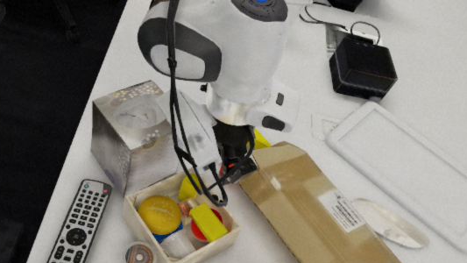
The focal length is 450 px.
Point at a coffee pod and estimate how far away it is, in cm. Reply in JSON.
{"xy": [145, 253], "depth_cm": 64.1}
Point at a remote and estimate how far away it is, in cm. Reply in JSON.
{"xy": [73, 238], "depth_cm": 66.0}
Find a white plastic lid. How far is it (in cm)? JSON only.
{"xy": [403, 172], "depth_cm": 90.2}
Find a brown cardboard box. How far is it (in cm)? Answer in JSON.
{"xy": [305, 229], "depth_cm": 70.9}
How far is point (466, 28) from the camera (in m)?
1.329
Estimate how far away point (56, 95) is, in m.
1.853
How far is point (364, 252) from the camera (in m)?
0.705
